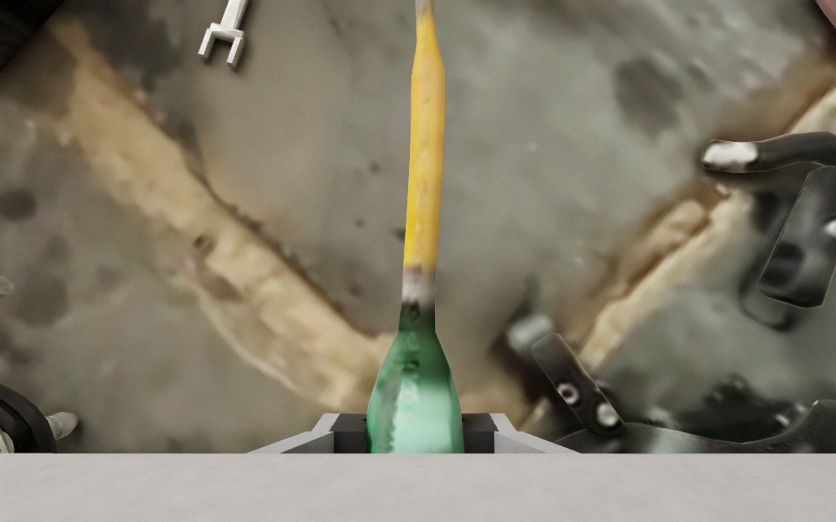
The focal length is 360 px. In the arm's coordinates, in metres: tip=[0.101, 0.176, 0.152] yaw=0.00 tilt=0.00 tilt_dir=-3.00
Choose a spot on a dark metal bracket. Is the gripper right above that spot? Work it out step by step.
Dark metal bracket: at (801, 280)
Spot straight below the gripper: (416, 387)
Gap right in the image ≈ 0.157 m
Gap up in the image ≈ 0.050 m
Image right, in the arm's axes = (cos(yaw), sin(yaw)) = (cos(0.00), sin(0.00)) = (1.000, 0.000)
Image up, in the arm's axes = (-sin(yaw), cos(yaw)) = (0.000, 1.000)
Move = gap right × image right + gap up × image up = 0.157 × (1.000, 0.000) + 0.050 × (0.000, 1.000) = (0.157, 0.050) m
New position = tip + move = (0.101, 0.176) + (0.157, 0.050) = (0.258, 0.226) m
Length of the move = √(0.157² + 0.050²) = 0.165 m
Lined up (within 0.02 m)? 0.165 ≥ 0.02, so no
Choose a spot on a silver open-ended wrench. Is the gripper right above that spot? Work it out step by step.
Silver open-ended wrench: at (224, 29)
Spot straight below the gripper: (416, 387)
Gap right in the image ≈ -0.096 m
Gap up in the image ≈ 0.176 m
Image right, in the arm's axes = (cos(yaw), sin(yaw)) = (cos(0.00), sin(0.00)) = (1.000, 0.000)
Image up, in the arm's axes = (-sin(yaw), cos(yaw)) = (0.000, 1.000)
Move = gap right × image right + gap up × image up = -0.096 × (1.000, 0.000) + 0.176 × (0.000, 1.000) = (-0.096, 0.176) m
New position = tip + move = (0.101, 0.176) + (-0.096, 0.176) = (0.005, 0.352) m
Length of the move = √((-0.096)² + 0.176²) = 0.200 m
Lined up (within 0.02 m)? 0.200 ≥ 0.02, so no
